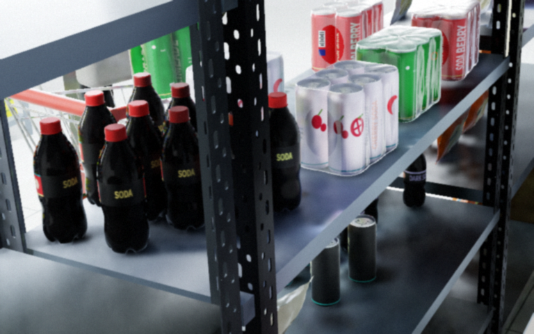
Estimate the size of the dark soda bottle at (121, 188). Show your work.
Real size: about 16.5 cm
Opposite edges: (114, 123), (129, 248)
Apparent size = sqrt((129 - 114)^2 + (248 - 123)^2) = 126 px
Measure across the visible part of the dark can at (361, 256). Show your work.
Real size: about 14.3 cm
Opposite edges: (361, 214), (361, 283)
Apparent size = 283 - 214 = 69 px
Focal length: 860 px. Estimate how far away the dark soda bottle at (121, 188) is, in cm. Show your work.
Depth = focal length * real size / apparent size = 860 * 16.5 / 126 = 112.6 cm
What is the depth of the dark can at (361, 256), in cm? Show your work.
Depth = focal length * real size / apparent size = 860 * 14.3 / 69 = 178.2 cm
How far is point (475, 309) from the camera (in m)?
2.175
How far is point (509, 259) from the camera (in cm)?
262.6
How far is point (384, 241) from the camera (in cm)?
195.2
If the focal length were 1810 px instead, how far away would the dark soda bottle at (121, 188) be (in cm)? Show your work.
Depth = focal length * real size / apparent size = 1810 * 16.5 / 126 = 237.0 cm
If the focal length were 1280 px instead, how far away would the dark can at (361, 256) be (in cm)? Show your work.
Depth = focal length * real size / apparent size = 1280 * 14.3 / 69 = 265.3 cm
